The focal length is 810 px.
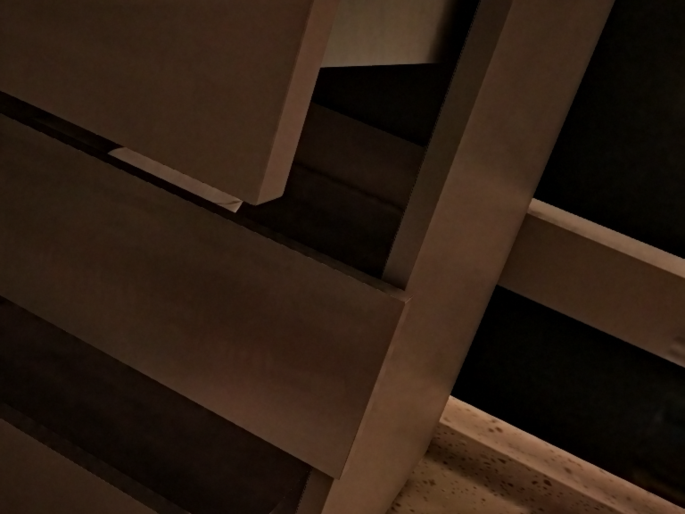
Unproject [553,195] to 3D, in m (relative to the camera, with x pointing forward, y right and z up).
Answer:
(1.193, 0.310, 0.090)

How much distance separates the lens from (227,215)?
56.8 cm

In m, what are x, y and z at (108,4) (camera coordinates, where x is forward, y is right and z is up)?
(0.261, -0.075, 0.081)

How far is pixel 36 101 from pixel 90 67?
0.088 ft

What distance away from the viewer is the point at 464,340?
1020 millimetres

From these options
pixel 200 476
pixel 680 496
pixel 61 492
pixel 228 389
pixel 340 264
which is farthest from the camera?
pixel 680 496

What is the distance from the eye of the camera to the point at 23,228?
63.2cm

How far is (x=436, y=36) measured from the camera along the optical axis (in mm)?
501

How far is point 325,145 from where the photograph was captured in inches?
43.51

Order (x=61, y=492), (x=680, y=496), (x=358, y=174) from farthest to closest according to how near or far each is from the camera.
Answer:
(x=680, y=496)
(x=358, y=174)
(x=61, y=492)

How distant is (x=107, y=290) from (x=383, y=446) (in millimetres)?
306

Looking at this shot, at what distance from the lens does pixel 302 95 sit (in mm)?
254

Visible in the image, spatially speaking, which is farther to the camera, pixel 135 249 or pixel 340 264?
pixel 135 249

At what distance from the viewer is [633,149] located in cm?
113.8

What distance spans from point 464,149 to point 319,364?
175 mm

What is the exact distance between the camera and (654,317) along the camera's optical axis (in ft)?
3.56

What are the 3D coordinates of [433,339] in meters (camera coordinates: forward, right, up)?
(0.769, 0.087, -0.078)

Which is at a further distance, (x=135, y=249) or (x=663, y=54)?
(x=663, y=54)

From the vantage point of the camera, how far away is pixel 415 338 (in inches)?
26.27

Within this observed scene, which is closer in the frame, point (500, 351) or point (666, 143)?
point (666, 143)

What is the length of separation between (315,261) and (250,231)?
0.169 feet

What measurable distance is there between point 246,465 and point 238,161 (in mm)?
700

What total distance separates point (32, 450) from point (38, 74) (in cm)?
49.3
